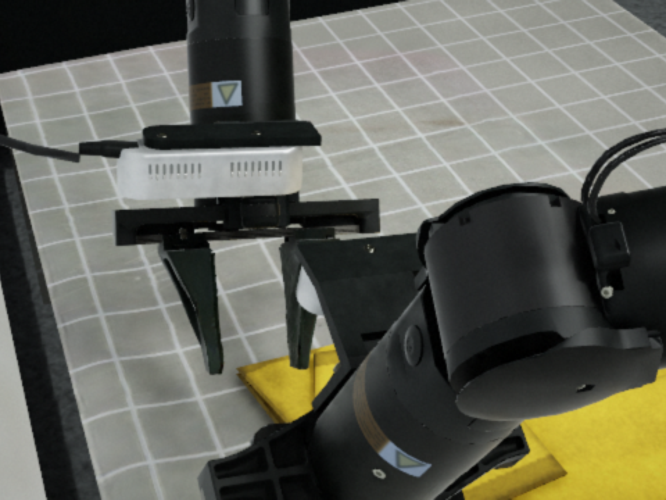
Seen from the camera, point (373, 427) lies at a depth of 457 mm.
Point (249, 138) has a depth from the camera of 598 mm.
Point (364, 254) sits 530 mm from the camera.
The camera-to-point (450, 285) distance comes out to 396 mm.
